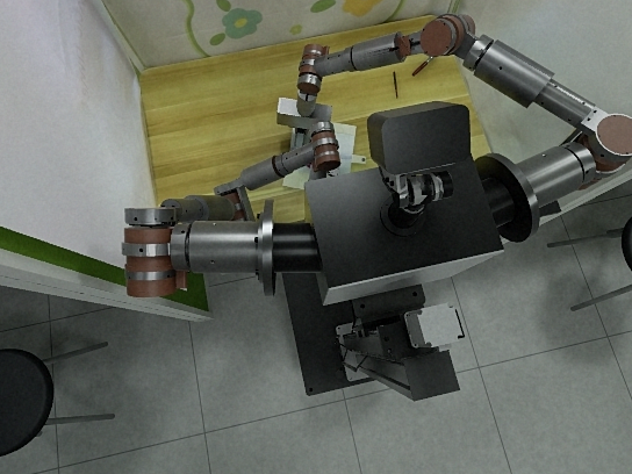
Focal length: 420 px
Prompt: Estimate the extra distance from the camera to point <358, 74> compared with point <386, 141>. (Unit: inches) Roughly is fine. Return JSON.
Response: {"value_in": 33}

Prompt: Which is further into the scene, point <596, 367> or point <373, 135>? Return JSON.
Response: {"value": "point <596, 367>"}

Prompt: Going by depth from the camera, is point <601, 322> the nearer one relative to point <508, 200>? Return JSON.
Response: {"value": false}

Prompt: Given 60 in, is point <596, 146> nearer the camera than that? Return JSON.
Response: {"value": true}

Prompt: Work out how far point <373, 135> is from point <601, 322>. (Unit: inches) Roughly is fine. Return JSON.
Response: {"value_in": 74}

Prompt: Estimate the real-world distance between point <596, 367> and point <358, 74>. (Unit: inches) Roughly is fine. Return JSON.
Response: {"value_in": 64}

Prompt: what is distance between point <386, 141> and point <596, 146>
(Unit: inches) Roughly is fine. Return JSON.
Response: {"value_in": 19}

